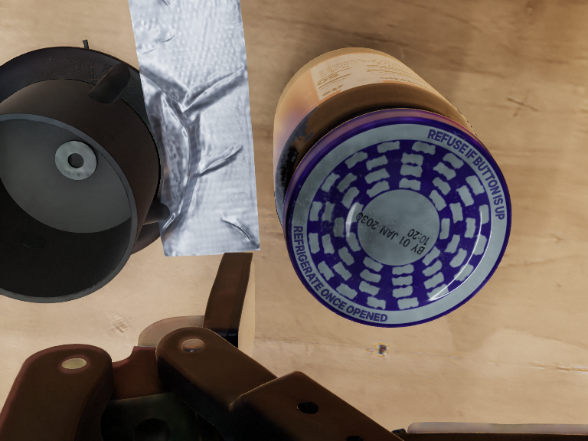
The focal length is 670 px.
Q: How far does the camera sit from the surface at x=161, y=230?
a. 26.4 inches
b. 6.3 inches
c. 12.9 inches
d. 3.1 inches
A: c
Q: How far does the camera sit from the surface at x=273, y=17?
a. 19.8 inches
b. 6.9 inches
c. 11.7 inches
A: c
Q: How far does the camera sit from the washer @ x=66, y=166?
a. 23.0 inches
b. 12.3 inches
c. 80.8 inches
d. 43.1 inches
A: b
